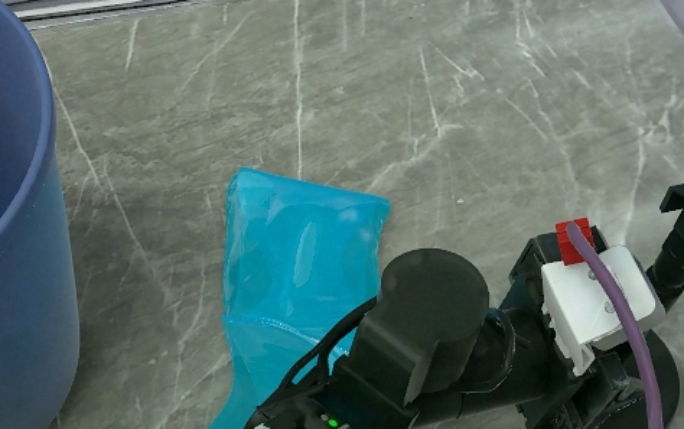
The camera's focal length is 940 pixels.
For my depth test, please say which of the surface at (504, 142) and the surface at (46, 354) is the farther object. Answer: the surface at (504, 142)
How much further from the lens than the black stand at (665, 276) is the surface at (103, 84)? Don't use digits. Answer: eleven inches
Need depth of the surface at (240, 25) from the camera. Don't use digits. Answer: thirty-four inches
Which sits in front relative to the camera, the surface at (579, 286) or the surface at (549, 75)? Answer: the surface at (579, 286)
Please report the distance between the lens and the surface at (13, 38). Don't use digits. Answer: twenty inches
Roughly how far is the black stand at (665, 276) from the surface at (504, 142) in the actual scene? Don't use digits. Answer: eleven inches
